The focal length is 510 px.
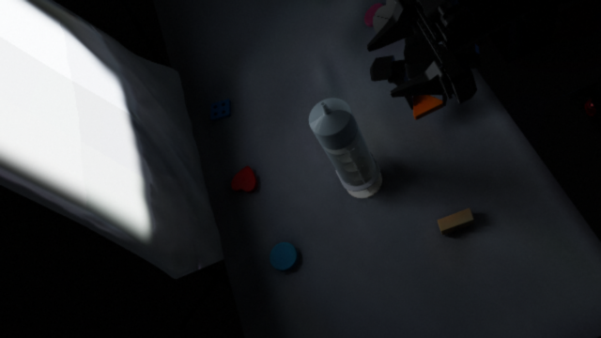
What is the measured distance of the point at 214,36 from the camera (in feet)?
4.205

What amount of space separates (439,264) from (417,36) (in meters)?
0.390

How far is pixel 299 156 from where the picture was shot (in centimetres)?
105.1

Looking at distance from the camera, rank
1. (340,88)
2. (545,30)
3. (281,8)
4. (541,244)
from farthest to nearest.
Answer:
(545,30), (281,8), (340,88), (541,244)

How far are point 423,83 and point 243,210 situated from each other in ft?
1.659

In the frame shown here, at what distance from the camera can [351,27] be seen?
3.779 ft

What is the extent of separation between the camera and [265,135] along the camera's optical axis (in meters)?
1.100

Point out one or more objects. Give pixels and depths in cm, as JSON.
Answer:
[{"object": "syringe", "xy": [336, 144], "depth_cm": 77.9}, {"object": "red heart block", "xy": [246, 176], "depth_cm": 105.4}, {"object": "blue round block", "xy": [282, 259], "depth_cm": 94.9}, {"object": "blue square block", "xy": [223, 112], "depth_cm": 115.9}, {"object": "tan block", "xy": [451, 222], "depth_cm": 86.9}, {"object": "orange triangular block", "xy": [421, 102], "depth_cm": 94.3}]

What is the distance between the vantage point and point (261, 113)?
113.0 cm

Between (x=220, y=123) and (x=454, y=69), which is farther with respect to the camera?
(x=220, y=123)

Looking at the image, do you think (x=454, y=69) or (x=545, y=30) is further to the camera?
(x=545, y=30)

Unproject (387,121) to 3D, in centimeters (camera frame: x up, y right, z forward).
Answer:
(9.5, 17.4, 101.9)

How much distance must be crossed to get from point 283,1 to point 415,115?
0.517m

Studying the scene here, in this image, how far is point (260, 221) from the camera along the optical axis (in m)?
1.015

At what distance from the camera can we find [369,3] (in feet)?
3.824

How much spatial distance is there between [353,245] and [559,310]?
1.132ft

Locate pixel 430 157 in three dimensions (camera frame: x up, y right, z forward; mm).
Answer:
(22, 245, 957)

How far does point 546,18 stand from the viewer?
1429 millimetres
